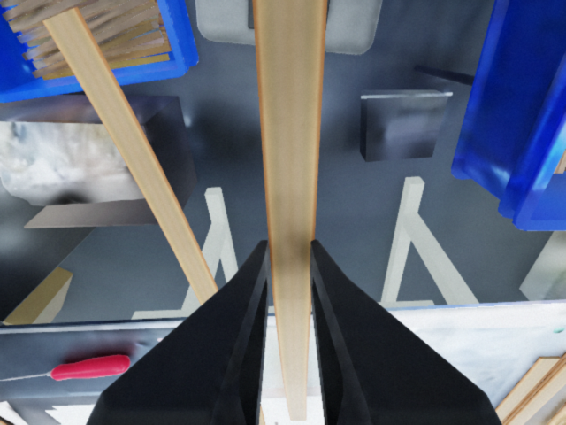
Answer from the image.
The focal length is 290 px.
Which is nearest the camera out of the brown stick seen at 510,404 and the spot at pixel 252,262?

The spot at pixel 252,262

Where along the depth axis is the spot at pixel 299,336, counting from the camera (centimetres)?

16 centimeters

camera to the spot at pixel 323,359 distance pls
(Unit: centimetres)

9 centimeters

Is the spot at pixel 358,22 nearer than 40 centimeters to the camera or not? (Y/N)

N

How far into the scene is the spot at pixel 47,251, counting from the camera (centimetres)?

108 centimeters

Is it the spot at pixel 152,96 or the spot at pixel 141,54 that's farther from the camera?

The spot at pixel 152,96

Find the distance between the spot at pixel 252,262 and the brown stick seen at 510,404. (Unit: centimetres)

37 centimeters

